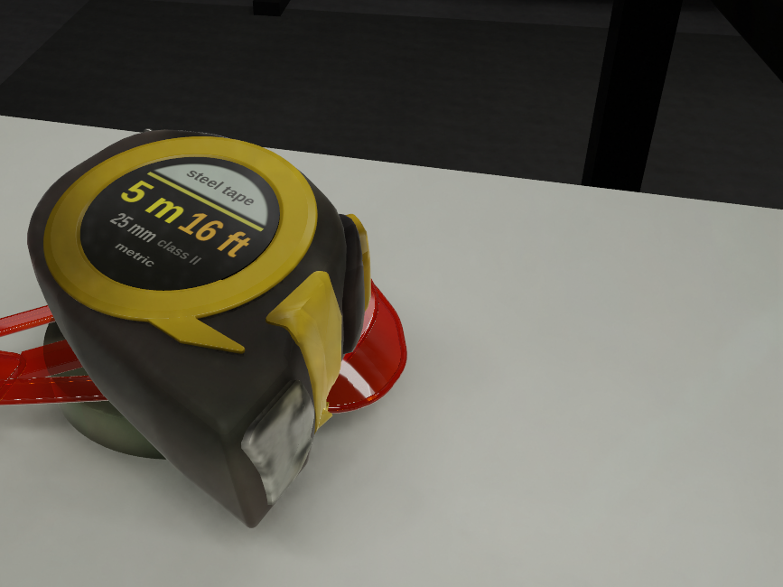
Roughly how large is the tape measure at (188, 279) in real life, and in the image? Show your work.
Real size ≈ 7.8 cm
Edges: (61, 176), (328, 393)
Apparent size = sqrt((328 - 61)^2 + (393 - 176)^2) = 344 px
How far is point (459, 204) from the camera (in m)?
0.333
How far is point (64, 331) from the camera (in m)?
0.212
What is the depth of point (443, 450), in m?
0.245
